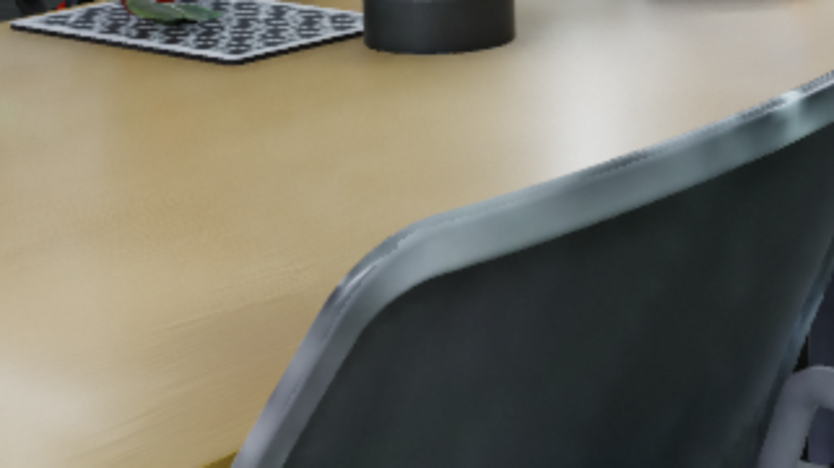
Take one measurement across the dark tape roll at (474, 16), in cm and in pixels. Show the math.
Actual size: about 12.2 cm
Opposite edges: (364, 13), (514, 13)
Size in the image = 514 - 364 = 150 px
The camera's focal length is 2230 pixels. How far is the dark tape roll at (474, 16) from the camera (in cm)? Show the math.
Depth = focal length * actual size / size in the image = 2230 * 12.2 / 150 = 181.4 cm
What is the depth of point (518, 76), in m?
1.691
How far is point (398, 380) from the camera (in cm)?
83.7
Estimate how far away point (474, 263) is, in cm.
80.5
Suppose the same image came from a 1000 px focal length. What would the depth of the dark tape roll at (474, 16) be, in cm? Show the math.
Depth = focal length * actual size / size in the image = 1000 * 12.2 / 150 = 81.3 cm
